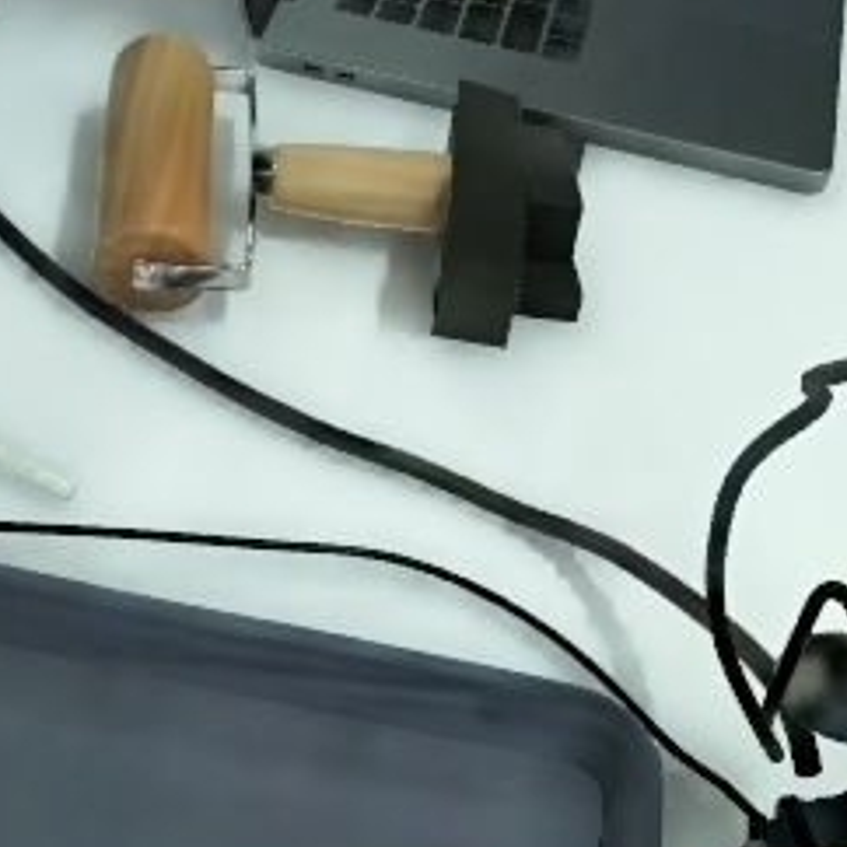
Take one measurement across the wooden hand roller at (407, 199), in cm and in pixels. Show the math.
Real size ~ 17.8 cm
Edge pixels: (98, 167), (580, 217)
Size in pixels = sqrt((580 - 98)**2 + (217 - 167)**2) = 485 px
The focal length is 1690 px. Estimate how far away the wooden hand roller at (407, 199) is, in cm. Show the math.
Depth = focal length * real size / size in pixels = 1690 * 17.8 / 485 = 62.0 cm
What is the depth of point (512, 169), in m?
0.634
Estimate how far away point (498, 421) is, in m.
0.601
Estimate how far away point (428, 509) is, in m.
0.570
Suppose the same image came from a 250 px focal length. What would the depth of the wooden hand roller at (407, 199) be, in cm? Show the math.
Depth = focal length * real size / size in pixels = 250 * 17.8 / 485 = 9.2 cm
